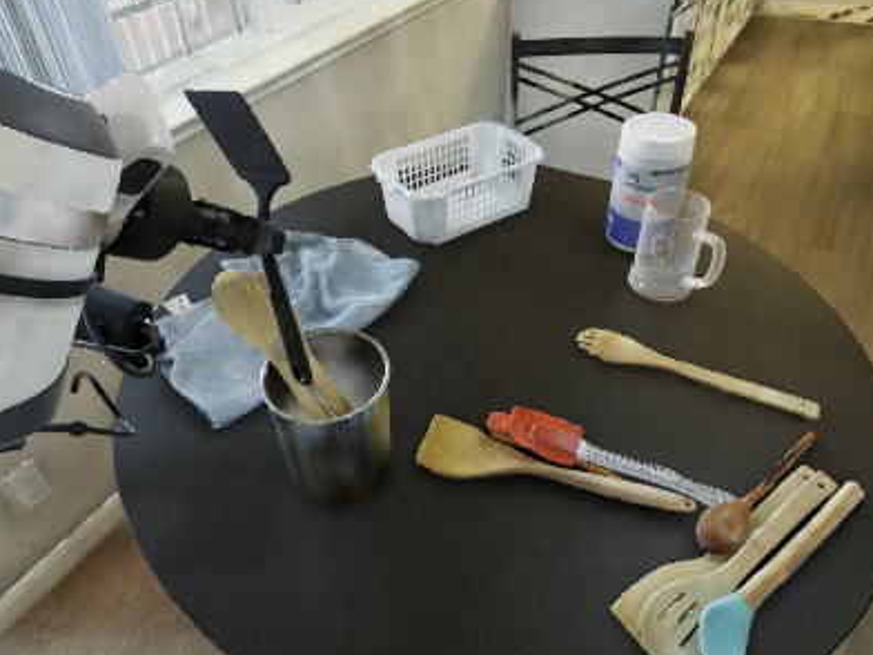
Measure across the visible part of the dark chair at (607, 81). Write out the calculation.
Actual size ≈ 43.3 cm
Edges: (510, 83), (685, 81)
Size in pixels = √((685 - 510)² + (83 - 81)²) = 175 px
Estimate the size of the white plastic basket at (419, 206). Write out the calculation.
Actual size ≈ 30.3 cm
Edges: (385, 207), (543, 154)
Size in pixels = √((543 - 385)² + (207 - 154)²) = 167 px
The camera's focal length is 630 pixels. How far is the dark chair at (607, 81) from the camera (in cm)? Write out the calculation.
Distance = focal length × actual size / size in pixels = 630 × 43.3 / 175 = 155.9 cm
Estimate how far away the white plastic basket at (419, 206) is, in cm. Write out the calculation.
Distance = focal length × actual size / size in pixels = 630 × 30.3 / 167 = 114.3 cm
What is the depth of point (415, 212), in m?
1.107
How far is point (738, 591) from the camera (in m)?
0.613
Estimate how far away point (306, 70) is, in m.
1.662
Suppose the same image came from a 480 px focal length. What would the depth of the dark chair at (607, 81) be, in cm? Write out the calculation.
Distance = focal length × actual size / size in pixels = 480 × 43.3 / 175 = 118.8 cm
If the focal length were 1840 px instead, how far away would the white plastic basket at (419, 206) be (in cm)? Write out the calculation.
Distance = focal length × actual size / size in pixels = 1840 × 30.3 / 167 = 333.8 cm
